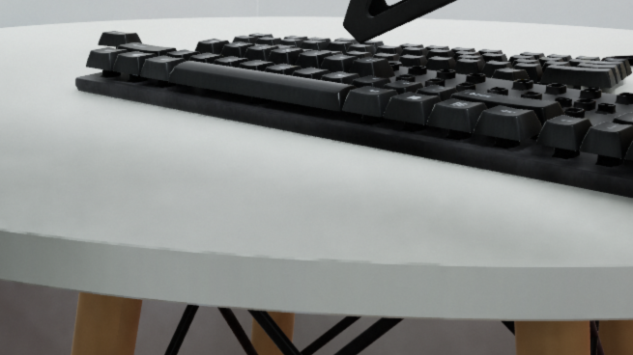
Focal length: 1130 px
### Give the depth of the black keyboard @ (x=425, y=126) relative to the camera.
It's about 49.4 cm away.

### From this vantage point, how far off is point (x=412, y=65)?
69.8 cm or so.

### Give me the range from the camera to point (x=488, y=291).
It's about 33.7 cm away.

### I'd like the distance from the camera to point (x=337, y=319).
Depth: 141.7 cm.

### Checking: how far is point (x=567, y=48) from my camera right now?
I'd estimate 88.4 cm.

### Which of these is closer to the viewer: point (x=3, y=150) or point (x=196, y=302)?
Point (x=196, y=302) is nearer.

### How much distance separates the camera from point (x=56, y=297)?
Around 113.2 cm.

